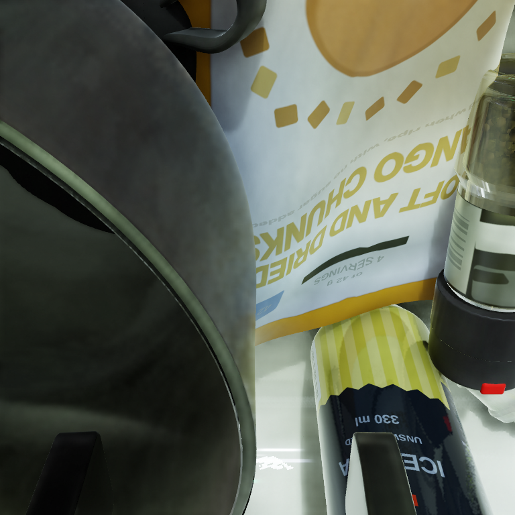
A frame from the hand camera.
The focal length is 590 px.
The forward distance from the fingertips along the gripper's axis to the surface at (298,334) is 0.15 meters.
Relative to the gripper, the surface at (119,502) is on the left.
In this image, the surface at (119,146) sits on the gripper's left.
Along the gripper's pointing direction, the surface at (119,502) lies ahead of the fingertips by 0.03 meters.
